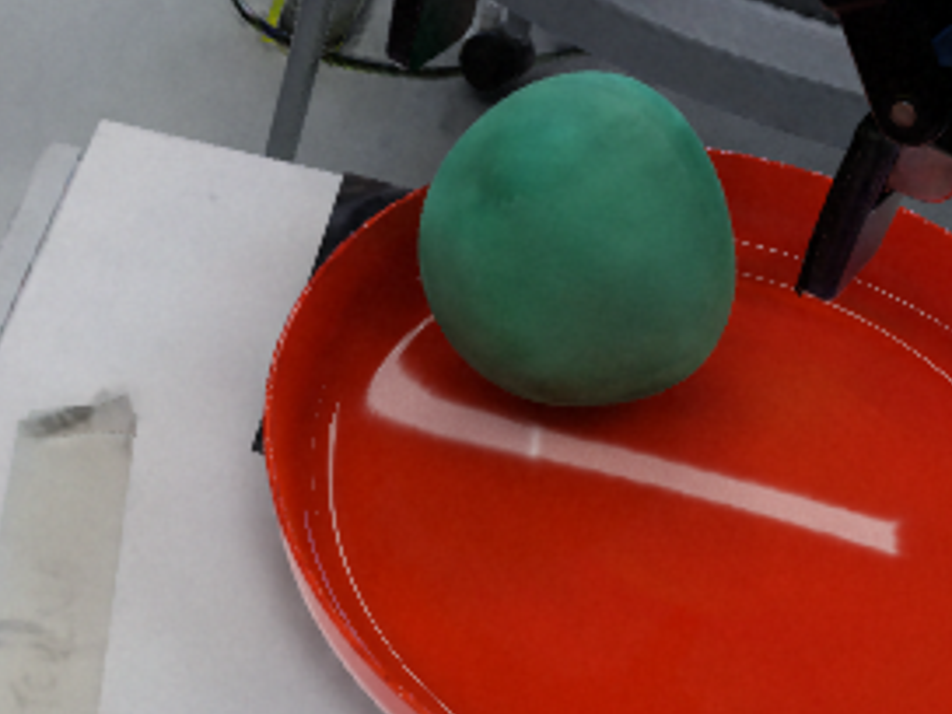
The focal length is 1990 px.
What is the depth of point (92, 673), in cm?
37.1
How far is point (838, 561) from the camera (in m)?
0.40
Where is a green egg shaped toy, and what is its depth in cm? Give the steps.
Pixel: (568, 246)
Endpoints: (577, 73), (577, 406)
Span in the image = 406 - 73 = 333 px
Physical span ≈ 6.5 cm
Distance from the camera = focal length * physical span / span in the image = 1990 * 6.5 / 333 = 38.8 cm
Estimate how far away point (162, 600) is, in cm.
38.3
